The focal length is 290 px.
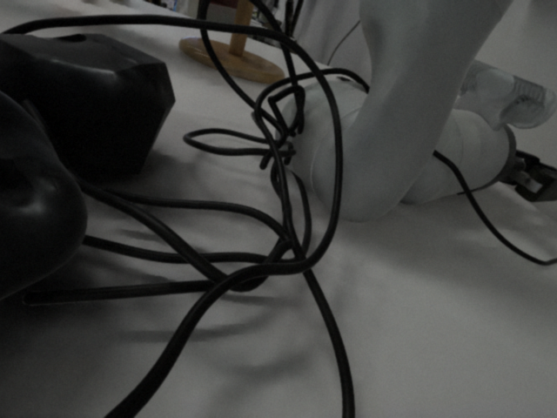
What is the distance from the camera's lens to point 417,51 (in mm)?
135

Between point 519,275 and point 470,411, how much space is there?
0.14 metres

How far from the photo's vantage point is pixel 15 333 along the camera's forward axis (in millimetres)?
84

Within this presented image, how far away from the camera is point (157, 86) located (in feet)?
0.49

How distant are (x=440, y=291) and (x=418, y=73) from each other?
0.11 m

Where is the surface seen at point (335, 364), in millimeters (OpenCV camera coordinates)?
(21, 56, 105)

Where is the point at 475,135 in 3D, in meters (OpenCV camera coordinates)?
(0.157, -0.058, 0.229)

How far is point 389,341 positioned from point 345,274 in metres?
0.04

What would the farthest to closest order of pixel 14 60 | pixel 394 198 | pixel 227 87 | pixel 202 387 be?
pixel 227 87 > pixel 394 198 > pixel 14 60 > pixel 202 387

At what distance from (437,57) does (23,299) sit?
0.601ft

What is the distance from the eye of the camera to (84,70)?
11.6 centimetres

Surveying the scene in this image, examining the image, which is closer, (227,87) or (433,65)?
(433,65)

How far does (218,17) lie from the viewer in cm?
130.3

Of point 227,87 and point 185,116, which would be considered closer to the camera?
point 185,116

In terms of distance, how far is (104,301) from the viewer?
0.10 meters

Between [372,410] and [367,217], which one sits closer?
[372,410]

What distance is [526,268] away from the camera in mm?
214

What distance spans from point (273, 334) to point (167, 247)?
57mm

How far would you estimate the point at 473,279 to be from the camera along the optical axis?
0.587 feet

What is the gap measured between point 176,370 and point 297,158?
0.441 ft

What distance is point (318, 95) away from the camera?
18.5 cm

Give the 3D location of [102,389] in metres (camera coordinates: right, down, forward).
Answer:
(-0.047, 0.048, 0.079)

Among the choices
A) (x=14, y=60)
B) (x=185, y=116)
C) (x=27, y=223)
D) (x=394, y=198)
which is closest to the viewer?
(x=27, y=223)
